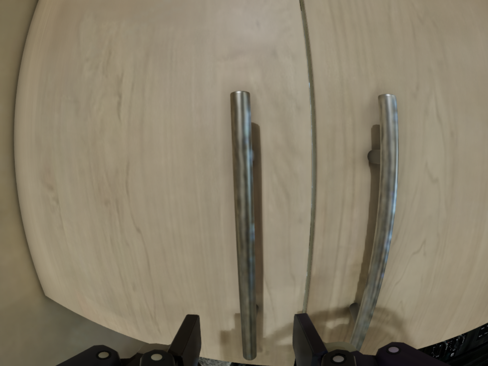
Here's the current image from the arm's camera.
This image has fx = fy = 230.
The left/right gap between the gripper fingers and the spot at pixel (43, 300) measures 35 cm left.
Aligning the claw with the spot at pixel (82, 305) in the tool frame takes 23 cm left and 8 cm down.
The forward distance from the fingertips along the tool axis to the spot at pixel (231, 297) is 8 cm.
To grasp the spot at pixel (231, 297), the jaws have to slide left.
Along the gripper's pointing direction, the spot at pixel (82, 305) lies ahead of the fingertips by 13 cm.
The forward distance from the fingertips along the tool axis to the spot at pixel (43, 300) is 15 cm.
